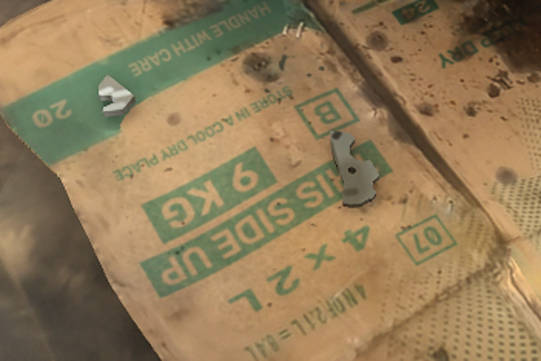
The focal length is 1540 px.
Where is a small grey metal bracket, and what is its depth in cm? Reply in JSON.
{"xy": [359, 196], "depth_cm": 111.8}
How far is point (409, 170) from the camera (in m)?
1.143
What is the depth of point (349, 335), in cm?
106.7
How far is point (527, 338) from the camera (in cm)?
107.5
